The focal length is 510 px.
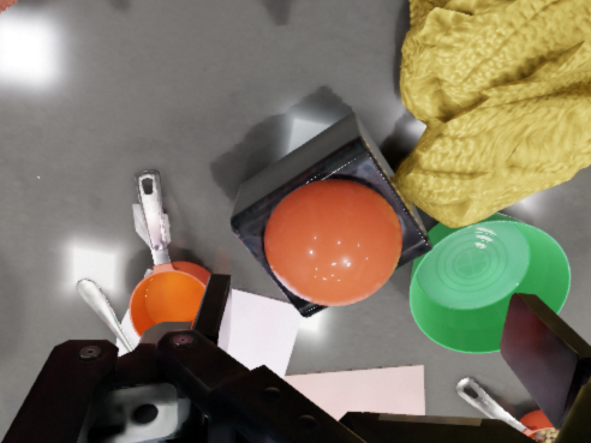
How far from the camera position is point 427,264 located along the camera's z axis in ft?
1.424

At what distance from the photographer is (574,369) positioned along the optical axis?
12.4 centimetres

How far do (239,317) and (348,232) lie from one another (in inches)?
7.69

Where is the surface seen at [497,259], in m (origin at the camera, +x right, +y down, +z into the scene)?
(0.168, 0.032, 0.430)

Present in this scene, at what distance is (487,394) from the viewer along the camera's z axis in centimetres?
48.2

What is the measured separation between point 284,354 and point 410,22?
0.303 meters

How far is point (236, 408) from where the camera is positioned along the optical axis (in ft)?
0.287

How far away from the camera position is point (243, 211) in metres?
0.343

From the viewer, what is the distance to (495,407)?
0.481 m

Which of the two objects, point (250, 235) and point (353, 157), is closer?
point (353, 157)

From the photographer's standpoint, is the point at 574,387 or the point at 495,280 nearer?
the point at 574,387

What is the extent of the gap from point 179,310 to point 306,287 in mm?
171

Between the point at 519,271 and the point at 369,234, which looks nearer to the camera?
the point at 369,234

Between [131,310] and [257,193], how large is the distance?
153 millimetres

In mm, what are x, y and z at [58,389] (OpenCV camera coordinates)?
(-43, 31, 92)

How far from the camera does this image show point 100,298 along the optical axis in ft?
1.490

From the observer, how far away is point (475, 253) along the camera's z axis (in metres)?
0.427
